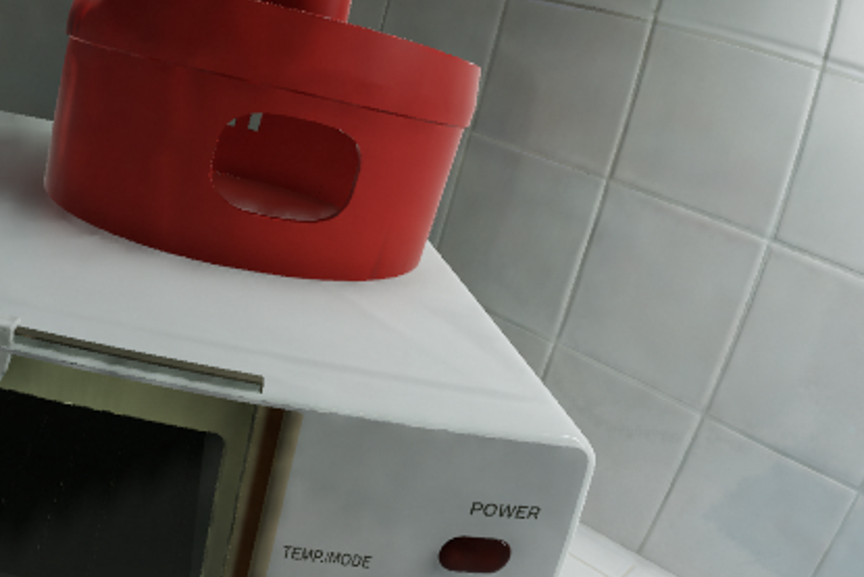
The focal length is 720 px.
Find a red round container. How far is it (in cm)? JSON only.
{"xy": [188, 78], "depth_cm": 15.3}
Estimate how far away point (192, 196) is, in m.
0.161
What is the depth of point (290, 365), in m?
0.125
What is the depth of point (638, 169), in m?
0.428
